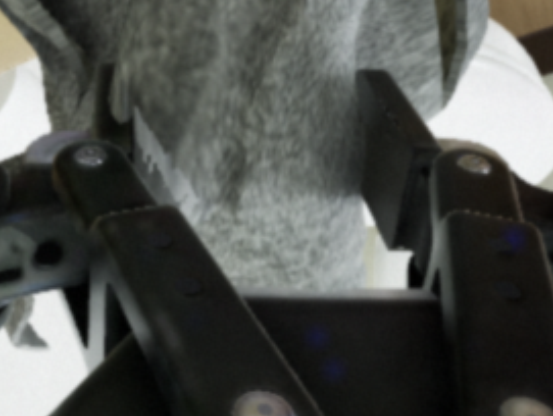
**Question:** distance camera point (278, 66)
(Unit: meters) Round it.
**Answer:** ~0.13 m.

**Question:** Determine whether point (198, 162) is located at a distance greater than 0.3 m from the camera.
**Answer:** No.

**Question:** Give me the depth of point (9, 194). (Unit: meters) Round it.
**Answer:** ~0.11 m.

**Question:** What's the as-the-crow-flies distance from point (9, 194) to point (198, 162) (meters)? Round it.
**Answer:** ~0.04 m.

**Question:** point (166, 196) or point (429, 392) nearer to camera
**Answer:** Point (429, 392).

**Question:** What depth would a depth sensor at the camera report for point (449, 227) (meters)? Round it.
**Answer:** ~0.11 m.

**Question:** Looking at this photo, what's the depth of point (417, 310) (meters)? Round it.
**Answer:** ~0.10 m.

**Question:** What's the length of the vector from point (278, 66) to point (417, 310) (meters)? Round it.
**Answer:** ~0.05 m.

